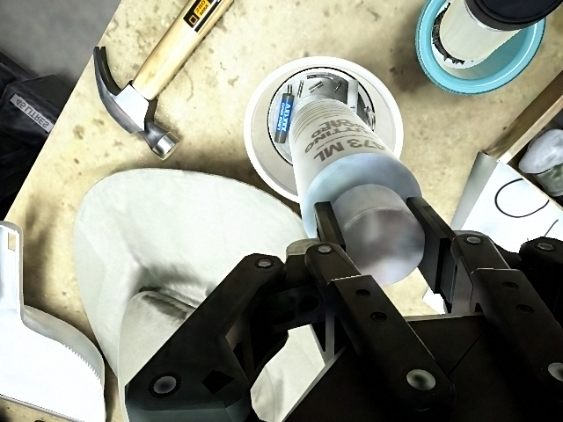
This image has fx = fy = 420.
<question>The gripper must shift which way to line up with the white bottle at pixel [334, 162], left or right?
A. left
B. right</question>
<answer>A. left</answer>
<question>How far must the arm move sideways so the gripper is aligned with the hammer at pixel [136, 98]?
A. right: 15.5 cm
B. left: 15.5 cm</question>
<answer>B. left: 15.5 cm</answer>
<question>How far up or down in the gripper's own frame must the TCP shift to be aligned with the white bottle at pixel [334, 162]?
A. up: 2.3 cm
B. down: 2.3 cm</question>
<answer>A. up: 2.3 cm</answer>
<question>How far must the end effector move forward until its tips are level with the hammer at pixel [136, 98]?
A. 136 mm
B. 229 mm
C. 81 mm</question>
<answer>B. 229 mm</answer>
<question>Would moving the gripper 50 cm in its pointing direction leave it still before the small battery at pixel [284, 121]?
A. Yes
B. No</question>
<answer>B. No</answer>
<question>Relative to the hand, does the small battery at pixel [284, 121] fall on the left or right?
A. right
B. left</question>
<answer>B. left</answer>
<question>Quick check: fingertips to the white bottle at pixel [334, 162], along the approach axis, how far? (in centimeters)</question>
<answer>0.8 cm</answer>
